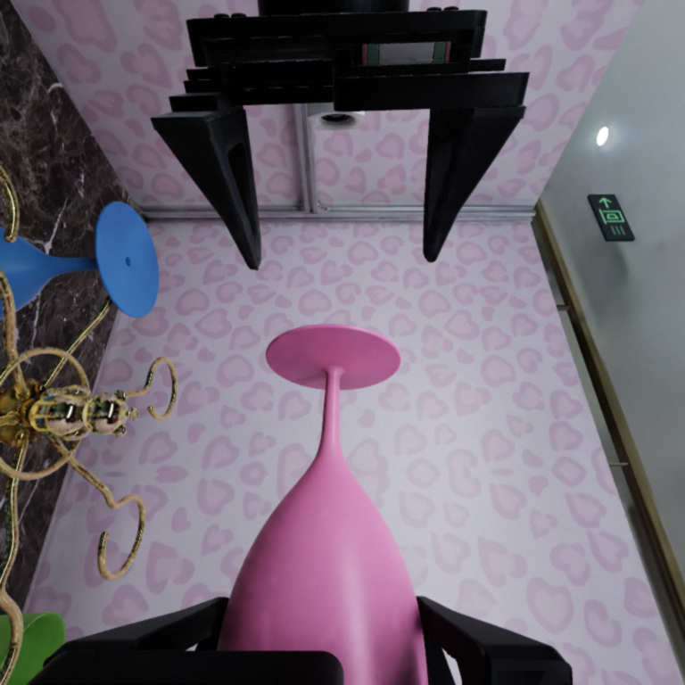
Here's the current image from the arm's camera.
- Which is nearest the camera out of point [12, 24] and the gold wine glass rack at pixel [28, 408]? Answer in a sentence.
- Comparing point [12, 24] and the gold wine glass rack at pixel [28, 408], the smaller distance from the camera belongs to the gold wine glass rack at pixel [28, 408].
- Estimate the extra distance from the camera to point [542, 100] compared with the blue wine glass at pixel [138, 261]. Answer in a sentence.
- The offset in depth of point [542, 100] relative to the blue wine glass at pixel [138, 261] is 44.9 cm.
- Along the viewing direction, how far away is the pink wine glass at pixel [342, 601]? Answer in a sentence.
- Measured from the camera, the pink wine glass at pixel [342, 601] is 12.3 cm away.
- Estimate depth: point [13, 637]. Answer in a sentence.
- Measured from the camera, point [13, 637] is 16.4 cm away.
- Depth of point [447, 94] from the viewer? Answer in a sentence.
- The z-distance from the camera to point [447, 94] is 13.5 cm.
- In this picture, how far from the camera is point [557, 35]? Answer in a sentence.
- Relative to the camera, point [557, 35] sits at a depth of 62.2 cm.
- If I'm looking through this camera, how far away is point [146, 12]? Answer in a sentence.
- The picture puts point [146, 12] at a depth of 58.6 cm.
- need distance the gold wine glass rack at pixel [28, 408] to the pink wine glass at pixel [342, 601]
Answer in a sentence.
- The real-world distance between the gold wine glass rack at pixel [28, 408] and the pink wine glass at pixel [342, 601] is approximately 18.0 cm.
